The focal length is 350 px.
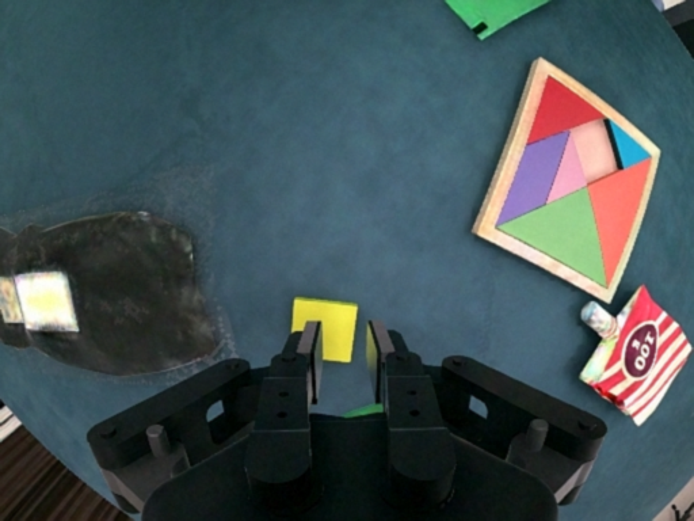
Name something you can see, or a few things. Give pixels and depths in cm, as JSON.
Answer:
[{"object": "red striped pouch", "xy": [652, 349], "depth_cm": 17.7}, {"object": "wooden tangram board", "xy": [591, 159], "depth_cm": 17.5}]

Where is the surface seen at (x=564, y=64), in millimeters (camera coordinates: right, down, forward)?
(139, -125, 166)

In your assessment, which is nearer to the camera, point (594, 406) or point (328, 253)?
point (328, 253)

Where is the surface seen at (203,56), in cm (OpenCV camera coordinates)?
(-8.3, -11.9, 16.6)

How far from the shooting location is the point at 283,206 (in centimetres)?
18.4

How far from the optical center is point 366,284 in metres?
0.193

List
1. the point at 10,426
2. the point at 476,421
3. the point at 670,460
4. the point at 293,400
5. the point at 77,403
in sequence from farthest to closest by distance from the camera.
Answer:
the point at 10,426 > the point at 670,460 > the point at 77,403 > the point at 476,421 > the point at 293,400

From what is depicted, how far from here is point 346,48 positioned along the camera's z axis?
16.7 cm

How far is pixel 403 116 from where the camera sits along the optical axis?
0.175m

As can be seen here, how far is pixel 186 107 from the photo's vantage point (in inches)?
6.77

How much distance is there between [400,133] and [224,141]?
0.097 metres

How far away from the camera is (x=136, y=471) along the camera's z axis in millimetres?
61

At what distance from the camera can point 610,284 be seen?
18.5 cm

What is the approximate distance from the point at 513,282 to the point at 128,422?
202 millimetres

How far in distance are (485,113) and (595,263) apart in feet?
0.386

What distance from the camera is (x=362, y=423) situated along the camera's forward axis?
0.078 meters

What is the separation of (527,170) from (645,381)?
0.598 feet

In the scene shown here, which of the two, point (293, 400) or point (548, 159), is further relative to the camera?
point (548, 159)
